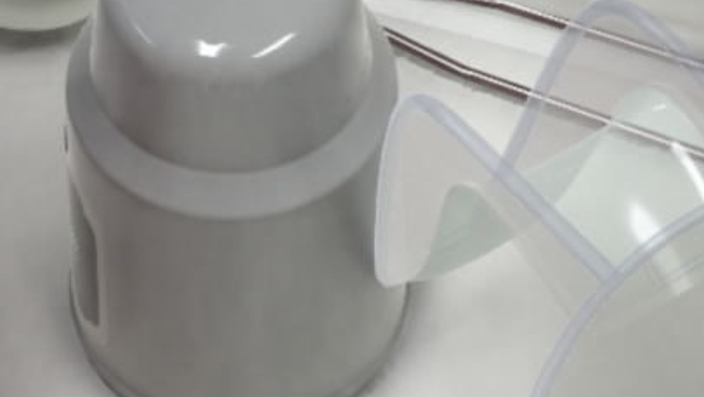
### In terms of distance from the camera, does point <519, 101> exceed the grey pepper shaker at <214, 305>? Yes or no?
yes

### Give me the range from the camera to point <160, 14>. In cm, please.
20 centimeters from the camera.

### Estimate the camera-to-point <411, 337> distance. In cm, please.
26 centimeters or so.

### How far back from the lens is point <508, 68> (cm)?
Depth: 29 centimeters.

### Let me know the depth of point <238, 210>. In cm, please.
I'd estimate 21 centimeters.

